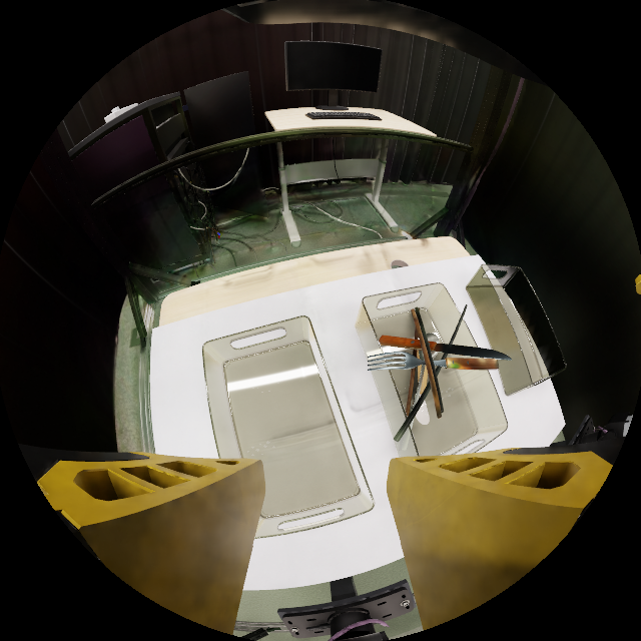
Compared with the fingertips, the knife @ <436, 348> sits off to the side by 16cm right.
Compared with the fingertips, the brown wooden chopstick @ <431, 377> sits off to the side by 12cm right.
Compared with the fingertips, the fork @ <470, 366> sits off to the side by 20cm right.
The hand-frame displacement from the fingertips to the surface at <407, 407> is 13cm right, 7cm down and 25cm forward.
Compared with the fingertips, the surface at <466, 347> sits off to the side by 19cm right.
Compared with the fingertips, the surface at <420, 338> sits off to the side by 14cm right.
